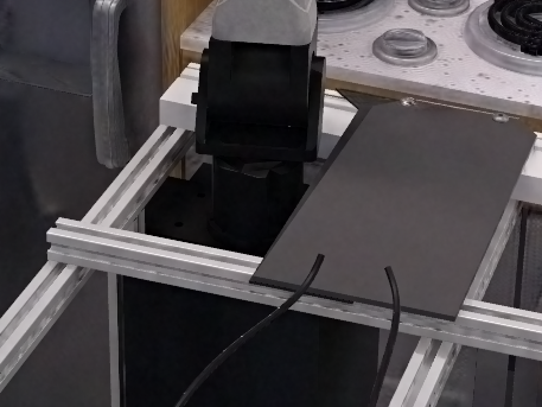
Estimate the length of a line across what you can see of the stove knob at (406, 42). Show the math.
Actual span: about 3.7 cm
Endpoints: (381, 42), (426, 42)
Apparent span = 426 - 381 = 45 px
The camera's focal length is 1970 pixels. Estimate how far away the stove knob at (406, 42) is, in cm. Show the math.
Depth = focal length * actual span / apparent span = 1970 * 3.7 / 45 = 162.0 cm
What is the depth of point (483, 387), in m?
1.674
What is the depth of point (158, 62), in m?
1.643
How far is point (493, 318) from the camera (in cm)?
115.4
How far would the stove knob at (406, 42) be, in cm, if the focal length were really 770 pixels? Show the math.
Depth = focal length * actual span / apparent span = 770 * 3.7 / 45 = 63.3 cm
